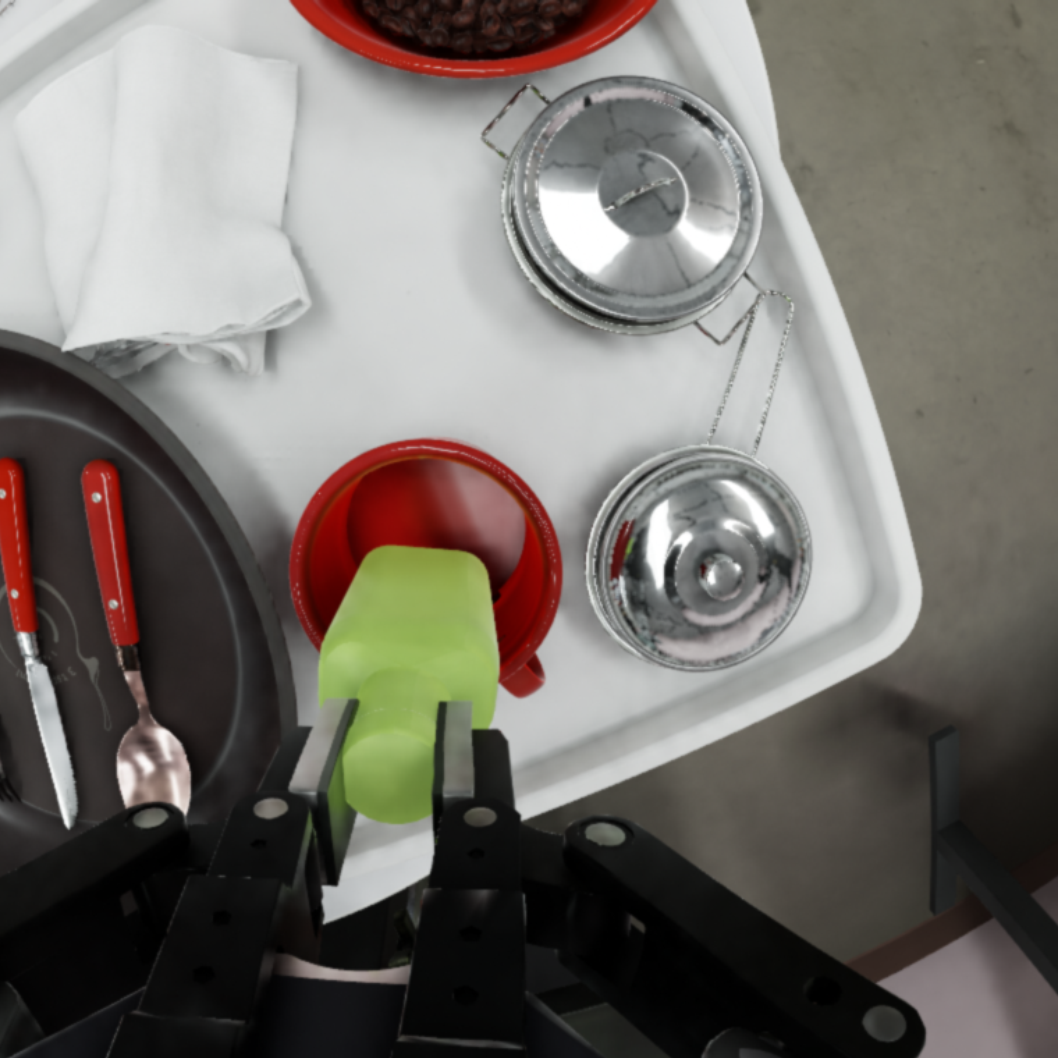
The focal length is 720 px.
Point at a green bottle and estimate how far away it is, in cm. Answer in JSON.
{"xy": [436, 606], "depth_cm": 17.7}
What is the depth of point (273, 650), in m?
0.262
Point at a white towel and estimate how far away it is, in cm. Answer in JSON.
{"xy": [112, 173], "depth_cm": 21.9}
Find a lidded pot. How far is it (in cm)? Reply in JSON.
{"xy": [588, 318], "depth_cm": 25.6}
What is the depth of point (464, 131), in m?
0.272
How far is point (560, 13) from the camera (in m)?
0.236
